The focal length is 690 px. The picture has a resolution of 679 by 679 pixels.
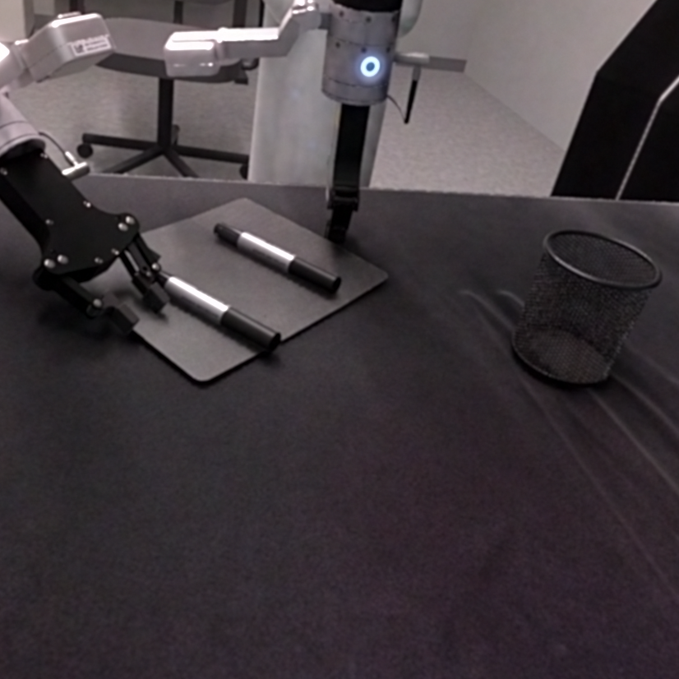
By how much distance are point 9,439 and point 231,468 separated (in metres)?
0.135

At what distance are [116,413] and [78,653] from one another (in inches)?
6.39

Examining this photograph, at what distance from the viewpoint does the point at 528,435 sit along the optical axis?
50.6cm

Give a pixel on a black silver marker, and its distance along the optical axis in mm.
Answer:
(279,256), 608 mm

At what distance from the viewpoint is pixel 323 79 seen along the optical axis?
1.889 feet

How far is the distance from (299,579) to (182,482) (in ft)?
0.303

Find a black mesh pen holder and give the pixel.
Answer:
(574,369)

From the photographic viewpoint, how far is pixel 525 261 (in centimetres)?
73.1

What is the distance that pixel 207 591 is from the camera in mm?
359

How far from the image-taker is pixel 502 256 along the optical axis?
0.731 metres

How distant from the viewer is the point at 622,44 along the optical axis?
148.6 centimetres

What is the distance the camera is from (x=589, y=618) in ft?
1.280

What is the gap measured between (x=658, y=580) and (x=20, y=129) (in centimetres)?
51.3

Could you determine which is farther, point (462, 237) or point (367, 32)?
point (462, 237)

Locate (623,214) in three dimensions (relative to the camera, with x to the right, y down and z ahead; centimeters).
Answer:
(35.8, -15.7, 88.6)

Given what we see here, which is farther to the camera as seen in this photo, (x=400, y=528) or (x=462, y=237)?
(x=462, y=237)

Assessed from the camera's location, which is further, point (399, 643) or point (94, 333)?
point (94, 333)

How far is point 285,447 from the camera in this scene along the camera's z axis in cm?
45.2

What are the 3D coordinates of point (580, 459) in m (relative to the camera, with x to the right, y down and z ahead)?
(0.168, 0.083, 0.494)
